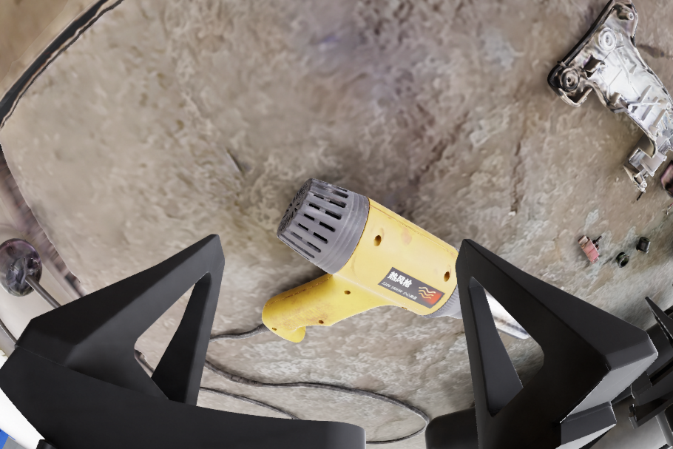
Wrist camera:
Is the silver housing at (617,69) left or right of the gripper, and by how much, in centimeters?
right: 20.4
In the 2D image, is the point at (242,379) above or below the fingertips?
Below.
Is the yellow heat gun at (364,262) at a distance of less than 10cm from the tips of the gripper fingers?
Yes.
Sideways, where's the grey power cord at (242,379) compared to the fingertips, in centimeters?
left: 11.6
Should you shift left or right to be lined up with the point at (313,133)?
left
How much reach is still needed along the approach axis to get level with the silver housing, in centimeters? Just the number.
10.7
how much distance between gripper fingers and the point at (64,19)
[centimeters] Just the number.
27.1
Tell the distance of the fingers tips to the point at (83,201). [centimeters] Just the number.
28.3
